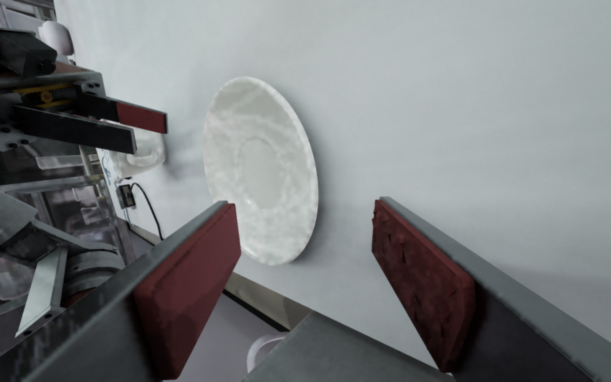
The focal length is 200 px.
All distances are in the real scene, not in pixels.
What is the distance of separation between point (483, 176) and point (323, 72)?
97 mm

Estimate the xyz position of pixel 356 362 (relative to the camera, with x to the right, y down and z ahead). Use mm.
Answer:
(35, 117, 140)

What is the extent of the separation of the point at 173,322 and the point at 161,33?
358mm

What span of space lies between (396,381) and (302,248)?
0.097m

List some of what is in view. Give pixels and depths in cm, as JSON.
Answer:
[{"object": "white saucer", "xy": [271, 192], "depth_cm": 17.2}, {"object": "black box", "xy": [127, 201], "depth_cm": 70.3}]

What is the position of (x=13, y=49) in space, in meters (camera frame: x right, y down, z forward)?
(-0.213, -0.103, 0.149)

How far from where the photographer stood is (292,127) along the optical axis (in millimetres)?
122

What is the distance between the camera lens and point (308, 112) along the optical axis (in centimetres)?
13.5

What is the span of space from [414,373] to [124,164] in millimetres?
415

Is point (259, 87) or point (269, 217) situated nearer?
point (259, 87)

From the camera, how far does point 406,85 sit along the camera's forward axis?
9.4 centimetres

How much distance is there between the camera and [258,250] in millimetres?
185

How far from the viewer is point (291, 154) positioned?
0.138 m

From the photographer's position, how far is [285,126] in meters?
0.131

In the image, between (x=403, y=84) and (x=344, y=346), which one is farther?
(x=344, y=346)

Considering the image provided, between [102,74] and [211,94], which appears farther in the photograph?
[102,74]

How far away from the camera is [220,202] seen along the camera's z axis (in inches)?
2.85

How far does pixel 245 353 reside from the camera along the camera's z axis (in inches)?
58.62
